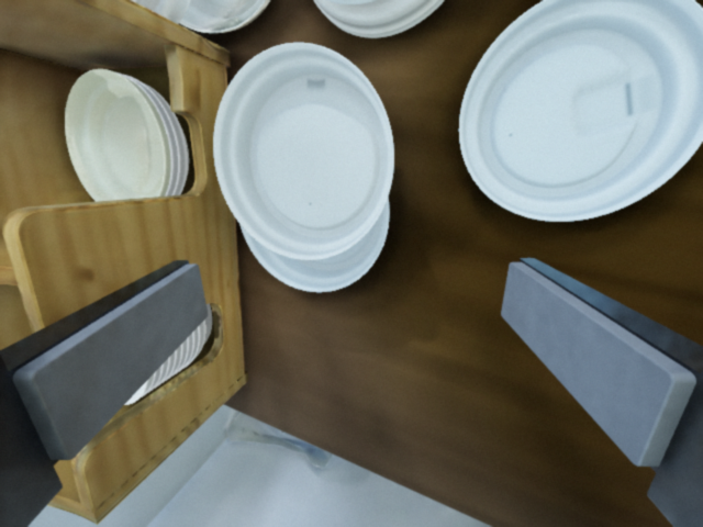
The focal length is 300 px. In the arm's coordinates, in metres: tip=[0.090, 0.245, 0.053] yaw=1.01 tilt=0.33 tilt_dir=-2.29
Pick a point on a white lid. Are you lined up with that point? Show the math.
White lid: at (289, 166)
Where the gripper would land: (405, 236)
Error right in the image ≈ -0.055 m
Error up in the image ≈ 0.037 m
Image right, in the arm's axes = (cos(yaw), sin(yaw)) = (cos(1.01), sin(1.01)) = (0.532, 0.847)
Image up, in the arm's axes = (-sin(yaw), cos(yaw)) = (-0.847, 0.532)
Move = error right × image right + error up × image up = -0.055 × (0.532, 0.847) + 0.037 × (-0.847, 0.532) = (-0.061, -0.027) m
Goal = tip + move = (0.090, 0.245) + (-0.061, -0.027) = (0.029, 0.218) m
Distance to move = √((-0.061)² + (-0.027)²) = 0.067 m
Lined up (within 0.02 m)? 0.067 ≥ 0.02, so no
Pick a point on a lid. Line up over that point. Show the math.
Lid: at (173, 144)
Where the gripper would land: (405, 236)
Error right in the image ≈ -0.128 m
Error up in the image ≈ 0.050 m
Image right, in the arm's axes = (cos(yaw), sin(yaw)) = (cos(1.01), sin(1.01)) = (0.532, 0.847)
Image up, in the arm's axes = (-sin(yaw), cos(yaw)) = (-0.847, 0.532)
Move = error right × image right + error up × image up = -0.128 × (0.532, 0.847) + 0.050 × (-0.847, 0.532) = (-0.110, -0.082) m
Goal = tip + move = (0.090, 0.245) + (-0.110, -0.082) = (-0.020, 0.163) m
Distance to move = √((-0.110)² + (-0.082)²) = 0.137 m
Lined up before moving (within 0.02 m)? 0.137 ≥ 0.02, so no
